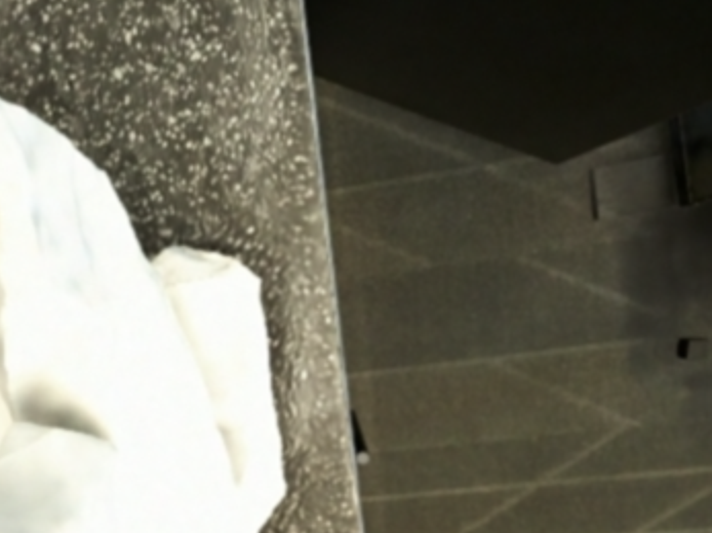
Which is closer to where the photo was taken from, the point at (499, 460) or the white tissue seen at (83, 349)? the white tissue seen at (83, 349)
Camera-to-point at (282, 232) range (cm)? 23.0 centimetres
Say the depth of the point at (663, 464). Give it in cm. 113.1 centimetres
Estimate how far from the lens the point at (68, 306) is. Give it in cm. 12.9 centimetres
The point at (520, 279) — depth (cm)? 111.5 centimetres
